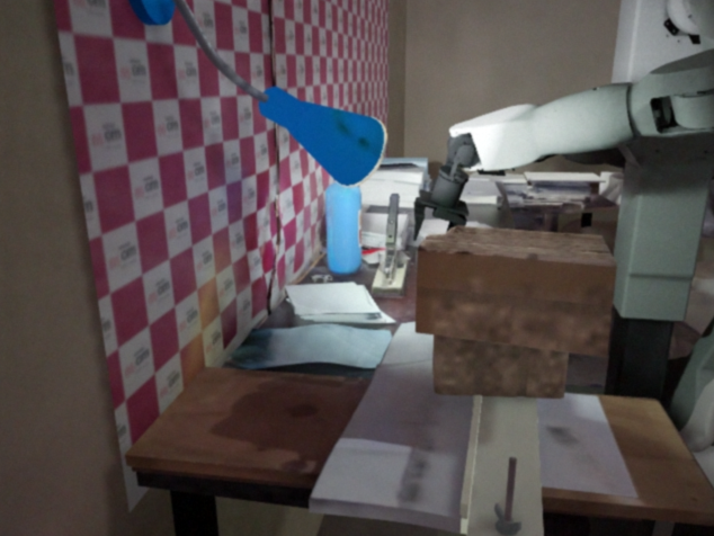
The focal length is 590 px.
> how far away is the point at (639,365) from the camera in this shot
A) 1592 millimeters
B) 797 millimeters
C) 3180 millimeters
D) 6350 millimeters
A
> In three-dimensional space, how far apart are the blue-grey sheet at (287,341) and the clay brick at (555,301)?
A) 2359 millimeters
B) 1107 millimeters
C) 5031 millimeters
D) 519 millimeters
D
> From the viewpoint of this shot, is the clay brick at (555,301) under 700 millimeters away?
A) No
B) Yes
B
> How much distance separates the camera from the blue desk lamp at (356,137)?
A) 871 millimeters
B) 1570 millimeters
A
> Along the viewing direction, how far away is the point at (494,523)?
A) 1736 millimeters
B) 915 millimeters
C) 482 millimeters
C
